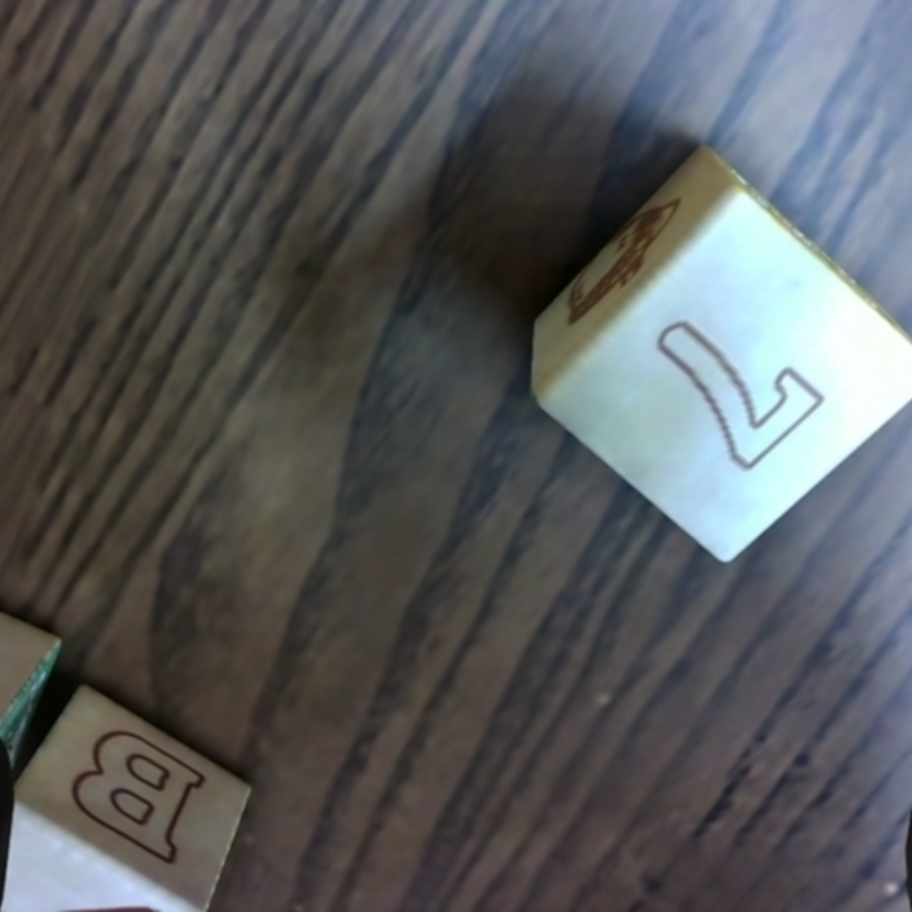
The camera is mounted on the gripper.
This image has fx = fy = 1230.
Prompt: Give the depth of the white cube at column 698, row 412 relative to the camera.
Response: 12.9 centimetres.

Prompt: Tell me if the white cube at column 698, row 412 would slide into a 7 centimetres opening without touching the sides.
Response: Yes.

